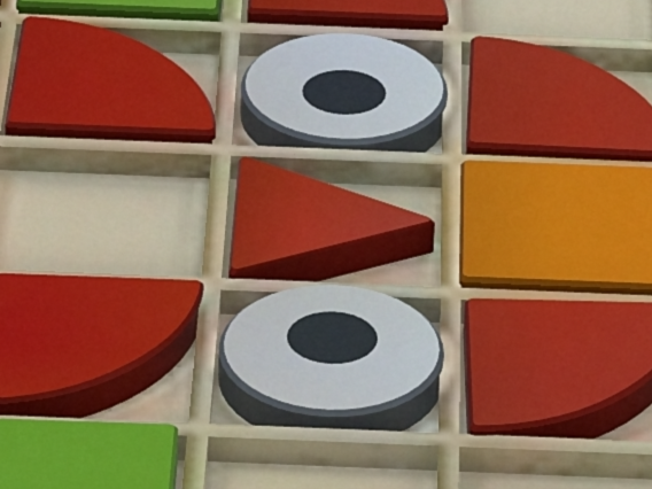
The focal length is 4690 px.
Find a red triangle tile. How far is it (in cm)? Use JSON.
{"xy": [269, 219], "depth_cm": 56.4}
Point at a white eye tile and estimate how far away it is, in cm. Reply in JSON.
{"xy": [363, 88], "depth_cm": 59.0}
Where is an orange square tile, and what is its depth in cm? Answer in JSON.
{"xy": [599, 250], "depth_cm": 56.3}
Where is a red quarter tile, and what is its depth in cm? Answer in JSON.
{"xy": [620, 352], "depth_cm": 54.5}
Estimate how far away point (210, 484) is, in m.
0.53
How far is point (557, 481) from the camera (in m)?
0.53
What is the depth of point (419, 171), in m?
0.58
